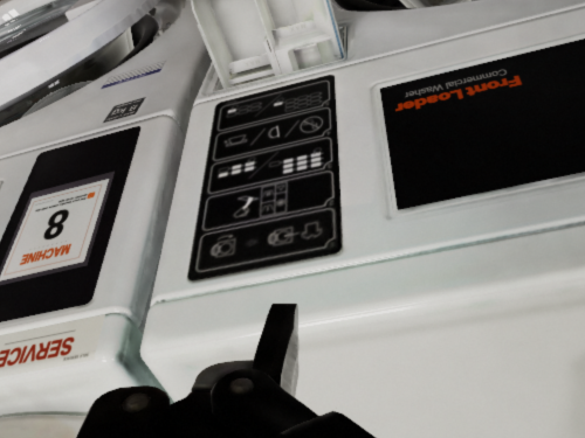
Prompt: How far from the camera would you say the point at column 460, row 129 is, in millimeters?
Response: It's about 414 millimeters away.

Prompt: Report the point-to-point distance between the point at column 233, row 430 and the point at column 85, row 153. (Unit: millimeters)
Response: Looks like 490 millimeters.

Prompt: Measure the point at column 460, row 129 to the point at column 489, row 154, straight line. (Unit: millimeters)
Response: Estimated: 35 millimeters.

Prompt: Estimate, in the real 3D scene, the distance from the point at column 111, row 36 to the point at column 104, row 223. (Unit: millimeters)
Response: I'd say 330 millimeters.

